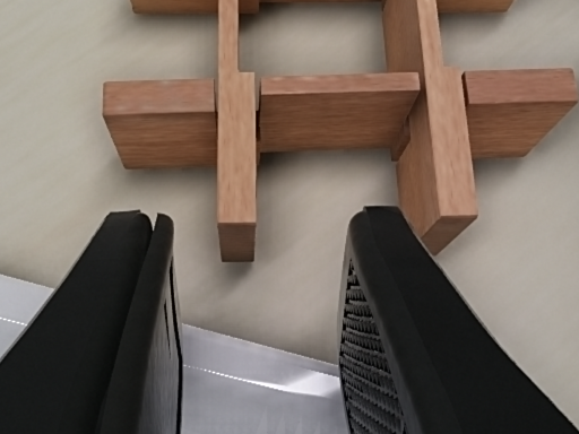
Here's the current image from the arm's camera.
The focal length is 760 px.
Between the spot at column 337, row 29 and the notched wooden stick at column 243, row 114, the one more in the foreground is the notched wooden stick at column 243, row 114.
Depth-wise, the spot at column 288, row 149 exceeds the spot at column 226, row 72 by 0.9 inches.
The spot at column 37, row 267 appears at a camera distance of 5.2 inches.
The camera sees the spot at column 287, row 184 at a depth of 5.5 inches.
